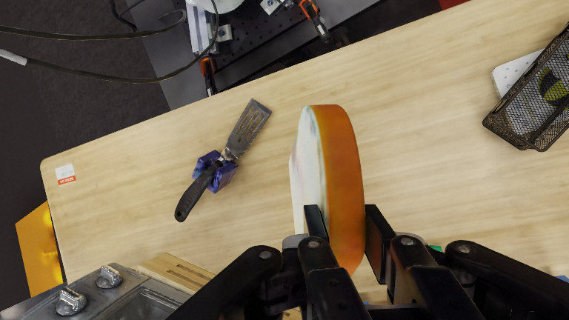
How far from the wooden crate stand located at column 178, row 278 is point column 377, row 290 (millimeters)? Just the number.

314

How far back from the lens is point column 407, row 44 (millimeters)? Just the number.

454

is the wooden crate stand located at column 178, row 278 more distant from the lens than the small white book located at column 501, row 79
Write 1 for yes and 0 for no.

1

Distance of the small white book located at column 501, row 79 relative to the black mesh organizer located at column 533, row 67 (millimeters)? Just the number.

39

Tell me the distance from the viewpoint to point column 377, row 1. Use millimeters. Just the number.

662

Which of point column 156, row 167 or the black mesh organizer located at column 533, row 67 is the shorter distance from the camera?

black mesh organizer located at column 533, row 67

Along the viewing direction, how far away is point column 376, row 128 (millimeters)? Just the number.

475

